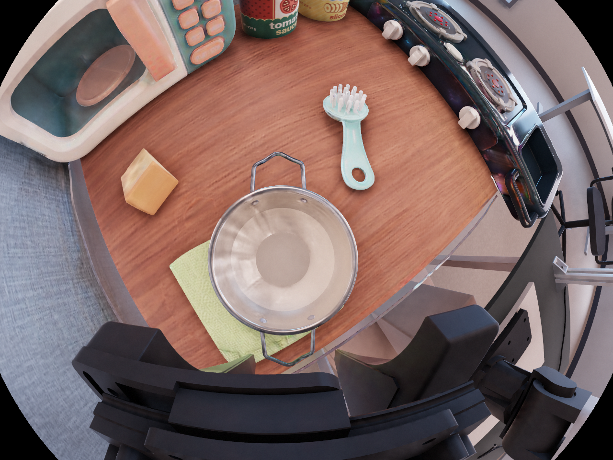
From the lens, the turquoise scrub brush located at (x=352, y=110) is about 17.7 cm away.
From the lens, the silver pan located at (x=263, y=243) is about 17.3 cm away.
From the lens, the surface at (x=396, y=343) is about 64.0 cm away.
